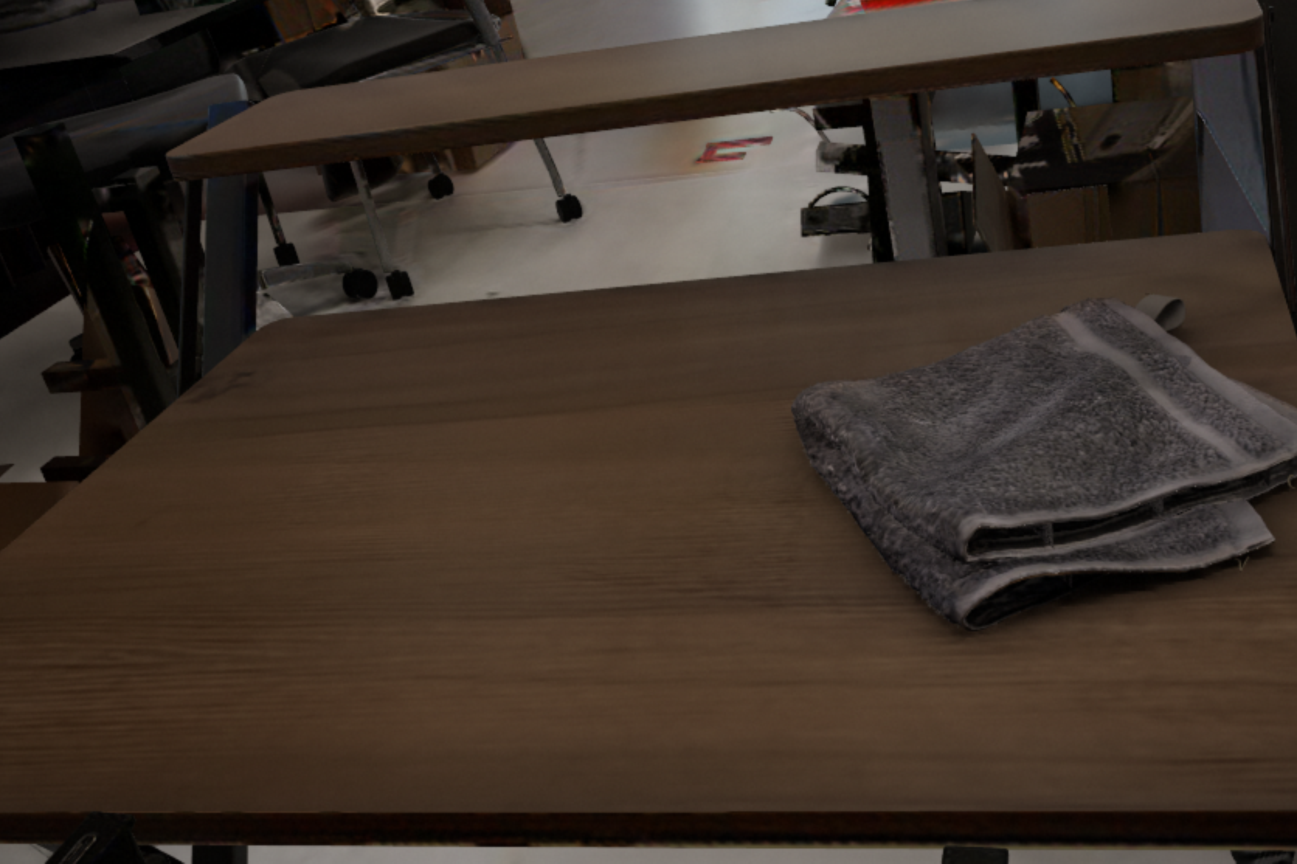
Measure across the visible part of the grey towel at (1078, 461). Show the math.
Actual size ≈ 19.1 cm
Opposite edges: (861, 529), (1278, 399)
Size in pixels = √((1278 - 861)² + (529 - 399)²) = 437 px
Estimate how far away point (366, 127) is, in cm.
82.2
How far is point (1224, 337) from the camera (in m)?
0.687
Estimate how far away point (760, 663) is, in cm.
52.2
